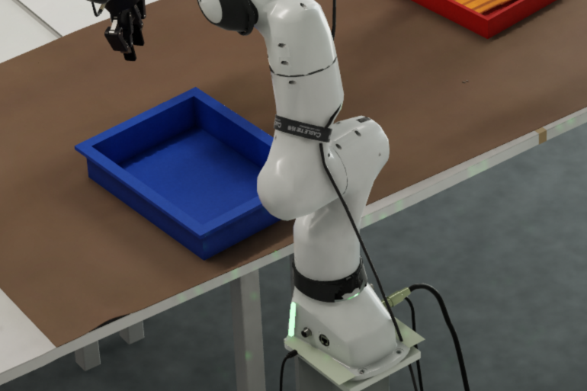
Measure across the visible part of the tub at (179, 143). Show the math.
True size: about 28.5 cm
Edge pixels: (131, 207), (272, 137)
Apparent size = sqrt((272 - 131)^2 + (207 - 137)^2) = 157 px
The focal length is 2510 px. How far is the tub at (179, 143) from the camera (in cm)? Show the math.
Distance = focal length * true size / apparent size = 2510 * 28.5 / 157 = 455.6 cm
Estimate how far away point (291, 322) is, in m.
4.278
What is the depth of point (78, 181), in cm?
455.6
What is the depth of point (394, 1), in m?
4.992
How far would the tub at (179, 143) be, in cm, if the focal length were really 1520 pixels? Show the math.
Distance = focal length * true size / apparent size = 1520 * 28.5 / 157 = 275.9 cm
